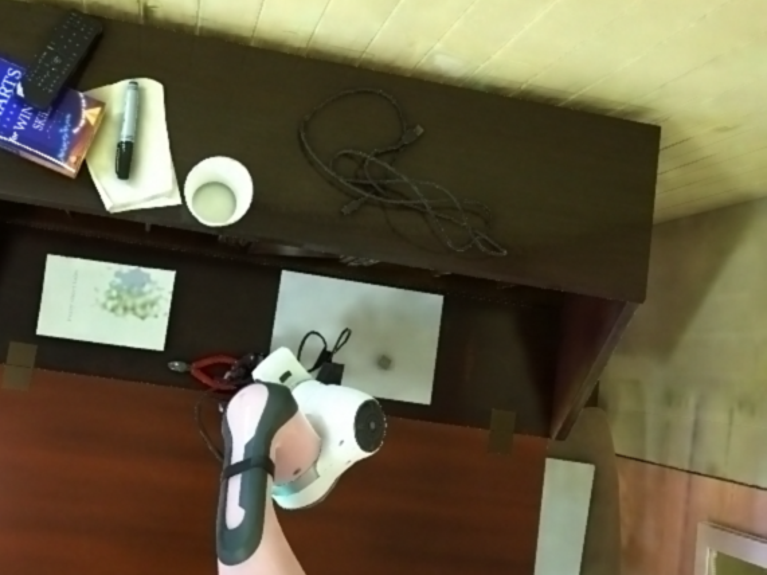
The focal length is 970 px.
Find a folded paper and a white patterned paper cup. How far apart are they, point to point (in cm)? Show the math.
Folded paper: pixel (149, 164), depth ≈ 134.1 cm
White patterned paper cup: pixel (231, 191), depth ≈ 135.2 cm
Difference in the image plane ≈ 11.8 cm
Depth difference = 135.2 − 134.1 = 1.1 cm
Straight-line distance = √(difference in the image plane² + depth difference²) = √(11.8² + 1.1²) = 11.9 cm
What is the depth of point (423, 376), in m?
1.63
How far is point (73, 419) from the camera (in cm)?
152.3
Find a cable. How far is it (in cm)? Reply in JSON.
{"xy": [414, 135], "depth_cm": 141.0}
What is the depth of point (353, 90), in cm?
140.8
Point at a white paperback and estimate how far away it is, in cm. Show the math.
Position in the image: (121, 317)
Opposite edges: (41, 294), (169, 311)
Apparent size = √((169 − 41)² + (311 − 294)²) = 129 px
Physical size ≈ 19.7 cm
Depth = focal length × physical size ÷ apparent size = 970 × 19.7 ÷ 129 = 148.1 cm
